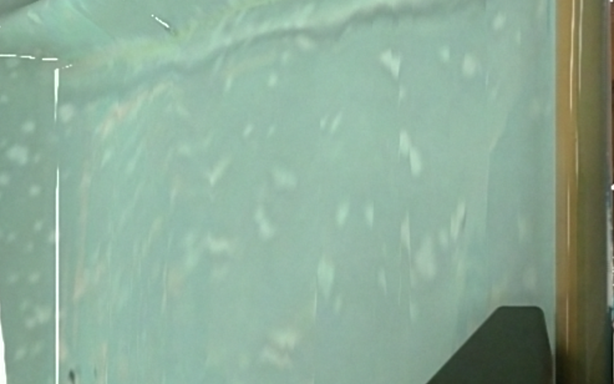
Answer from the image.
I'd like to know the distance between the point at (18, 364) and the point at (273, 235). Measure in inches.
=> approx 2.5 inches
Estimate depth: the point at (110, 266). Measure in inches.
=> Its depth is about 7.5 inches.
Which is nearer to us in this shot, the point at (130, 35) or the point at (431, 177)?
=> The point at (431, 177) is in front.
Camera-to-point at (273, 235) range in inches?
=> Maybe 6.2 inches.
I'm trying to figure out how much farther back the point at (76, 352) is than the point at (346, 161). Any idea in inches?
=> 2.0 inches behind.
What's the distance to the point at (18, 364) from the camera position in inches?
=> I'd say 7.9 inches.
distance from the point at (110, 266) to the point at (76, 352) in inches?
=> They're about 0.6 inches apart.
